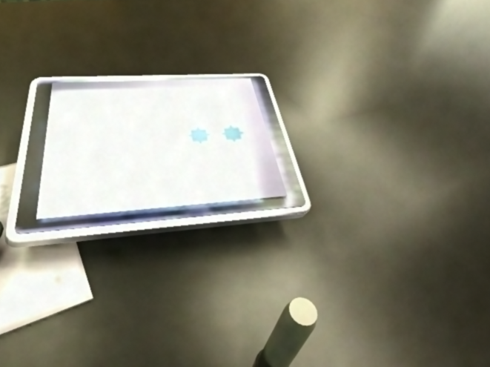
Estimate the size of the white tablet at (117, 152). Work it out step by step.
Actual size ≈ 27.6 cm
Opposite edges: (17, 163), (287, 135)
Size in the image = sqrt((287 - 17)^2 + (163 - 135)^2) = 271 px
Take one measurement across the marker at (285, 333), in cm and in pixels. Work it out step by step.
Actual size ≈ 1.8 cm
Opposite edges: (274, 328), (303, 343)
Size in the image = sqrt((303 - 274)^2 + (343 - 328)^2) = 33 px
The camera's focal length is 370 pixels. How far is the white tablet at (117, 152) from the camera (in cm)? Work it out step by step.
Depth = focal length * actual size / size in the image = 370 * 27.6 / 271 = 37.7 cm
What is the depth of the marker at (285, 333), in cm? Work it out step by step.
Depth = focal length * actual size / size in the image = 370 * 1.8 / 33 = 20.2 cm
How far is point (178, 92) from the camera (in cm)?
42.4
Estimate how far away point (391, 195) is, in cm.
45.1
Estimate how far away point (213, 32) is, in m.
0.75
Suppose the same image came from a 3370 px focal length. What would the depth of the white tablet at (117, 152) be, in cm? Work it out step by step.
Depth = focal length * actual size / size in the image = 3370 * 27.6 / 271 = 343.2 cm
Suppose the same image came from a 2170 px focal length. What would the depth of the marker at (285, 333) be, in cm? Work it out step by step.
Depth = focal length * actual size / size in the image = 2170 * 1.8 / 33 = 118.4 cm
